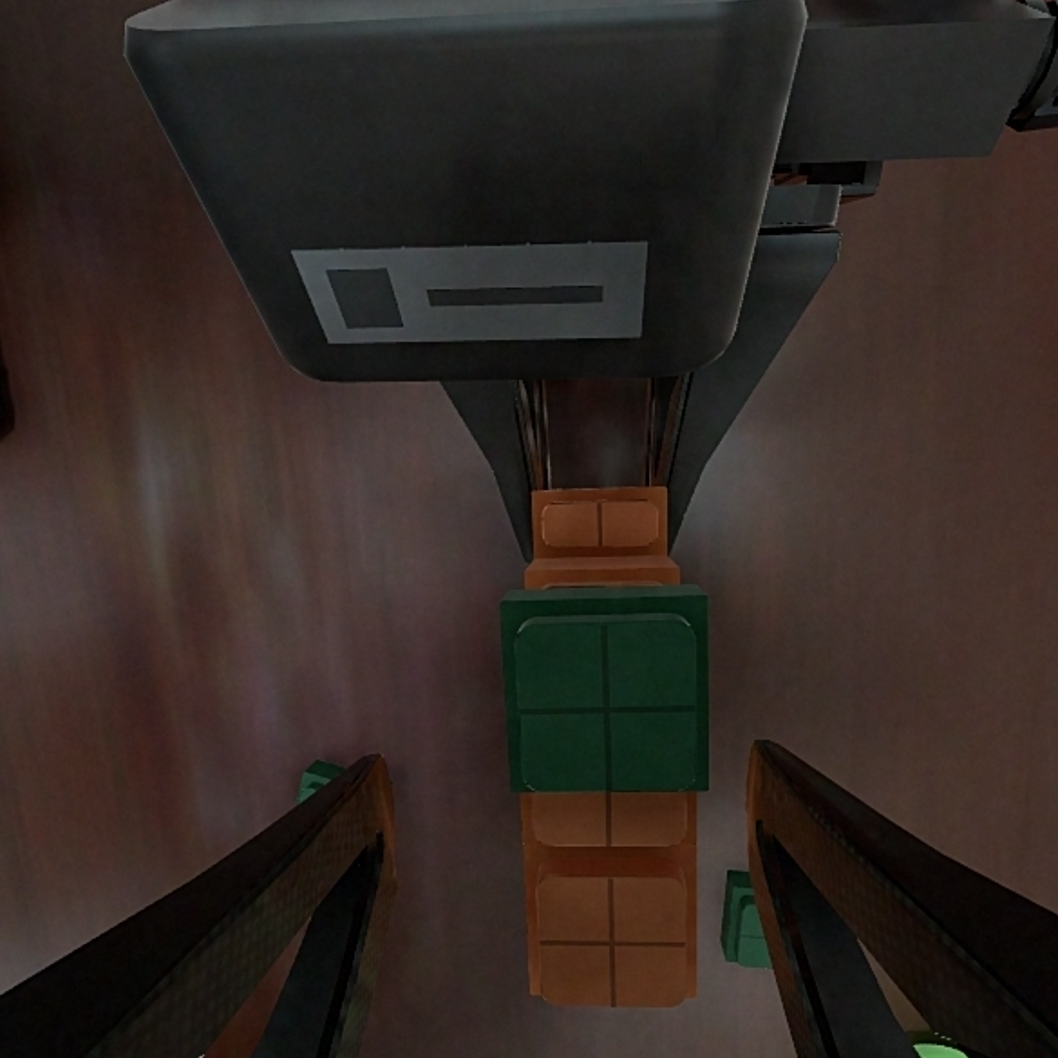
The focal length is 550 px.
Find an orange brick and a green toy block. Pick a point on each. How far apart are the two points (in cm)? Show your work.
Orange brick: at (610, 897), depth ~ 9.6 cm
Green toy block: at (570, 659), depth ~ 8.0 cm
Difference in the image plane ~ 4.5 cm
Depth difference = 9.6 - 8.0 = 1.6 cm
Straight-line distance = sqrt(difference in the image plane**2 + depth difference**2) = sqrt(4.5**2 + 1.6**2) = 4.8 cm
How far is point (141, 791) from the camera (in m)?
0.221
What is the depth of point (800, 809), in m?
0.071
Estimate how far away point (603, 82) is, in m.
0.031
